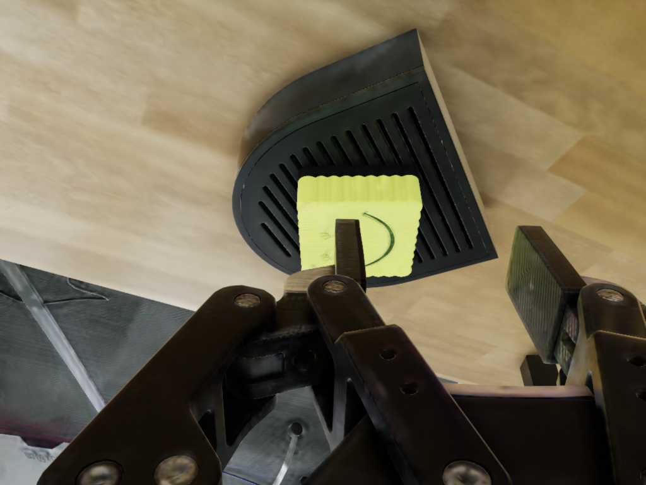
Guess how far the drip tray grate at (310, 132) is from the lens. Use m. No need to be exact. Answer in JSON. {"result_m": 0.23}
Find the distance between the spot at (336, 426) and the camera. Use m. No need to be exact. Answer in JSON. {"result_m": 0.11}
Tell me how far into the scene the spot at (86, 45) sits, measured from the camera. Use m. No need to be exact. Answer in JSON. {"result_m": 0.23}
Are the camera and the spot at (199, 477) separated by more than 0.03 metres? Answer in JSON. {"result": true}
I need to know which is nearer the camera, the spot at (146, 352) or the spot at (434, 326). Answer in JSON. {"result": "spot at (434, 326)"}
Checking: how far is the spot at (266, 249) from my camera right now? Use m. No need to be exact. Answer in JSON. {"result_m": 0.28}
